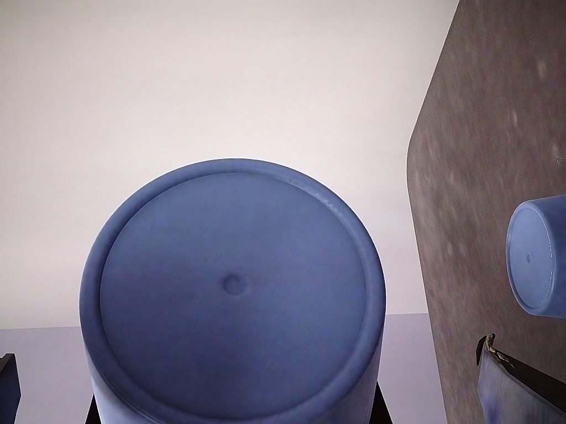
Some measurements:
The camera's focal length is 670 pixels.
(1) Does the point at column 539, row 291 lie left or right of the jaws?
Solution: right
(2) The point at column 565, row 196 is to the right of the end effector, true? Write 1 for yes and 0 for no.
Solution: 1
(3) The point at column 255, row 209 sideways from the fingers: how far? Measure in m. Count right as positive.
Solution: 0.001
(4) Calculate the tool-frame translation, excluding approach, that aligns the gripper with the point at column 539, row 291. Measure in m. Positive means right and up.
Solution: [0.136, -0.059]
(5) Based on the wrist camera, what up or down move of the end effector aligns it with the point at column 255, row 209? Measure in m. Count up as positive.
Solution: 0.033
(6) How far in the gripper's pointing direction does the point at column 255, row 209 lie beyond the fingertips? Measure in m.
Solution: 0.005
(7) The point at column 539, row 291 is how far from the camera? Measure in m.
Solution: 0.316
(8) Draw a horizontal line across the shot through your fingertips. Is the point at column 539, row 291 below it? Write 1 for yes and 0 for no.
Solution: 0
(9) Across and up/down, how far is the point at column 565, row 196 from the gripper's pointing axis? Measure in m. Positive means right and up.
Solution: [0.151, -0.017]
